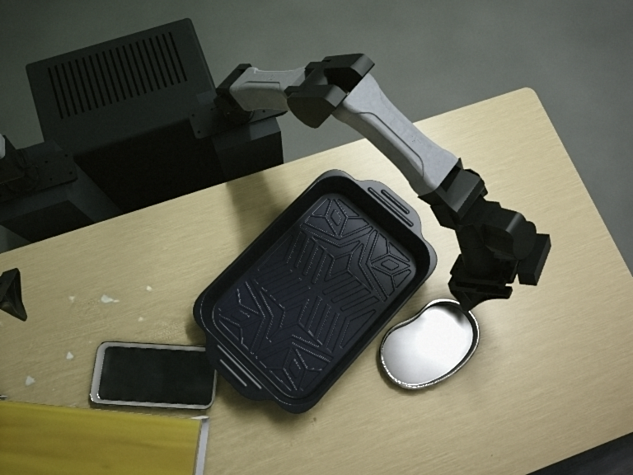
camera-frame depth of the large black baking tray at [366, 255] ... 107 cm
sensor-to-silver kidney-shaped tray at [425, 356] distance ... 102 cm
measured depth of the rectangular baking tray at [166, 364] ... 101 cm
